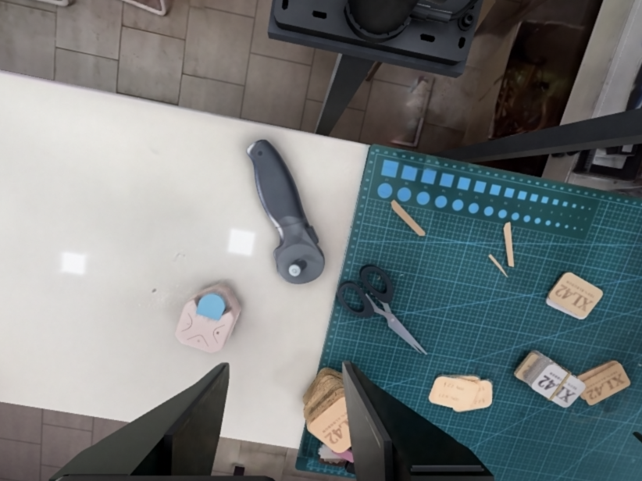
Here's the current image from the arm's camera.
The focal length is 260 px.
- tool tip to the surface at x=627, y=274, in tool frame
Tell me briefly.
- Head 0.411 m to the right, 0.052 m up and 0.165 m forward.
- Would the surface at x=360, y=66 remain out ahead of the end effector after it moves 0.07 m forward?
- Yes.
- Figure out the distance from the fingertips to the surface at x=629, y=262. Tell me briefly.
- Looks like 0.446 m.
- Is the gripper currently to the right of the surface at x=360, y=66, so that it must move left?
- No.
